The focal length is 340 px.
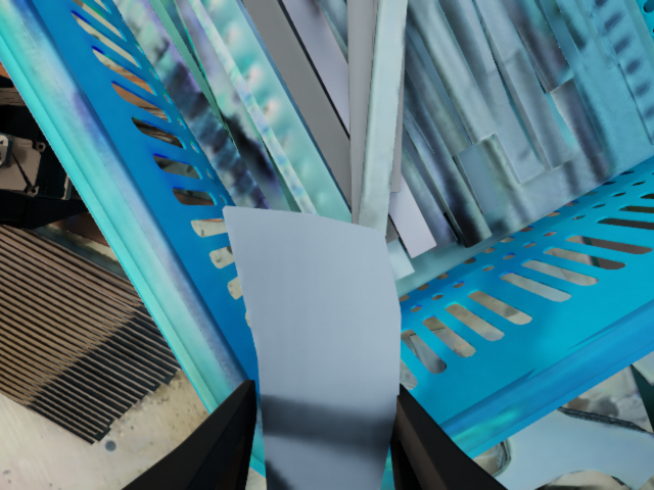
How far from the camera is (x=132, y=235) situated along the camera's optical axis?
133mm

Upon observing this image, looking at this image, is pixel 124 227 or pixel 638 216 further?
pixel 638 216

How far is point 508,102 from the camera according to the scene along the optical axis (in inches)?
8.42

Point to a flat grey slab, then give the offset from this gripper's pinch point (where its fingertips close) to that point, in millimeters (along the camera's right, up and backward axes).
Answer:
(315,344), offset (-2, 20, 12)

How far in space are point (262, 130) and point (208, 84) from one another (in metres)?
0.039

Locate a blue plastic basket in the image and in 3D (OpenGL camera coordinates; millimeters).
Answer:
(616,312), at (134, -31, -158)

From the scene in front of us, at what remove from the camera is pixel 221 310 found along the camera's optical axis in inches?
5.86

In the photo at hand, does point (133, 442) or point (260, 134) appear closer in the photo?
point (260, 134)

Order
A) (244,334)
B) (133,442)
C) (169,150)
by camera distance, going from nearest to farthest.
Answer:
(244,334) → (169,150) → (133,442)

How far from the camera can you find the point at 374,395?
0.092 meters

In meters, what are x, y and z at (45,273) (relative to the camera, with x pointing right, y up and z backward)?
(-0.228, -0.023, -0.279)

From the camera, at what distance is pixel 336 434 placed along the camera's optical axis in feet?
0.305

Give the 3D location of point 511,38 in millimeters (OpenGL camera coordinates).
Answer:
(115, 129, -212)

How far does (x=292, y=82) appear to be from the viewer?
190 millimetres

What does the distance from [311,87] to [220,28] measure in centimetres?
5.8

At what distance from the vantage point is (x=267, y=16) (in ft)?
0.616

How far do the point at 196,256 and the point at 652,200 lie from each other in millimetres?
282

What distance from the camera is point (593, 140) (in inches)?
8.85

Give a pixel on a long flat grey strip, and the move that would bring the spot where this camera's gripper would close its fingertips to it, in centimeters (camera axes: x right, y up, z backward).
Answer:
[268, 11], offset (-3.1, 17.4, -8.3)

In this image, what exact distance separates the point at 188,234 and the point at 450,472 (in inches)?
5.30
